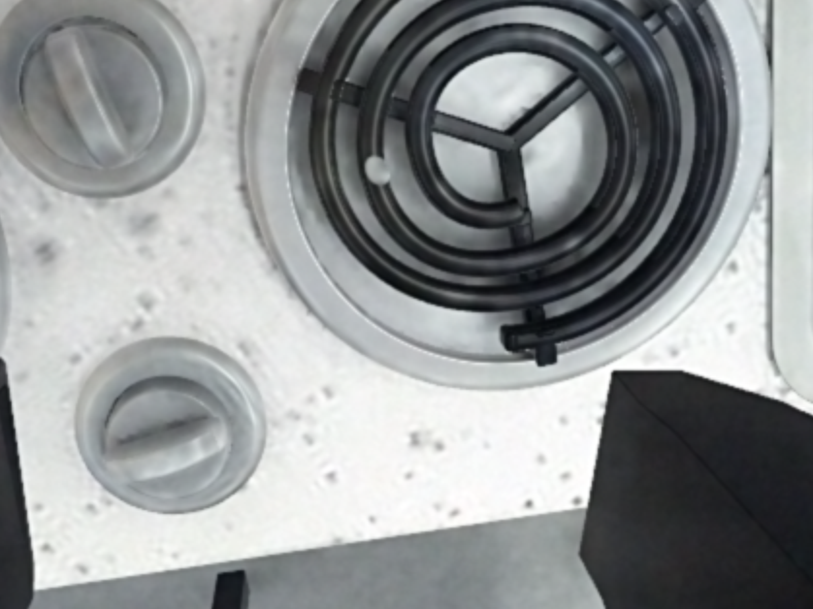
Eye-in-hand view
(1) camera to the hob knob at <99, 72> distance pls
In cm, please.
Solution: The camera is 18.3 cm from the hob knob at <99, 72>.
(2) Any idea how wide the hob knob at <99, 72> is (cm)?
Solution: Best guess: 3.5 cm.
